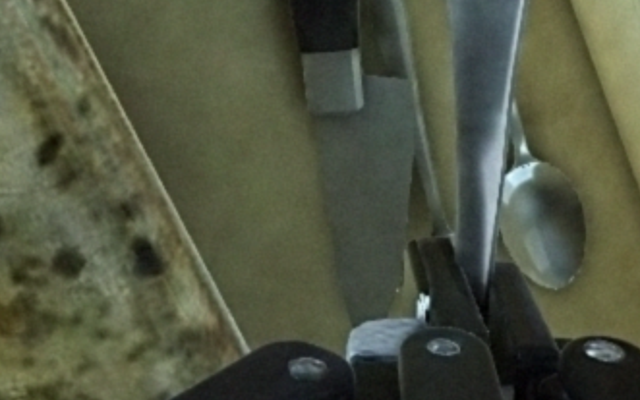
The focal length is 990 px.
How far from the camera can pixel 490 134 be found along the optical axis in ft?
0.515

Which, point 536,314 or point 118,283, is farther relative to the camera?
point 118,283

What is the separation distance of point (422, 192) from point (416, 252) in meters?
0.220

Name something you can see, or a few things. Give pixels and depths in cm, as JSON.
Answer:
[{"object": "black handled knife", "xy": [325, 6], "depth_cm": 33.9}]

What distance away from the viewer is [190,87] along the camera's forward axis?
0.368 metres

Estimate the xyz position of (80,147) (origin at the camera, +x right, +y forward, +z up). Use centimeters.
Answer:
(-5.2, 21.6, 1.1)

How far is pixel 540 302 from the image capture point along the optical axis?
0.401 meters

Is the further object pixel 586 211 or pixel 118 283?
pixel 586 211

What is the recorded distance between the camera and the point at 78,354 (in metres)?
0.230

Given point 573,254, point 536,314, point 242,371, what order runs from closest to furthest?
1. point 242,371
2. point 536,314
3. point 573,254

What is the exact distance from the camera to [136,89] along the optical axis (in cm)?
36.8

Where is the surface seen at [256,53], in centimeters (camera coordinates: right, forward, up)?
(-2.4, 36.4, 5.4)

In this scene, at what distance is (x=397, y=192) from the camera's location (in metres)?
0.374

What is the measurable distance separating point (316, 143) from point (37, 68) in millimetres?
177

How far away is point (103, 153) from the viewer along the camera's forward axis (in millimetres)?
219

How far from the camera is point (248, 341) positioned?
1.327ft

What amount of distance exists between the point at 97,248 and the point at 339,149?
6.44 inches

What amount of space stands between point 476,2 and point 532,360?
5.6 centimetres
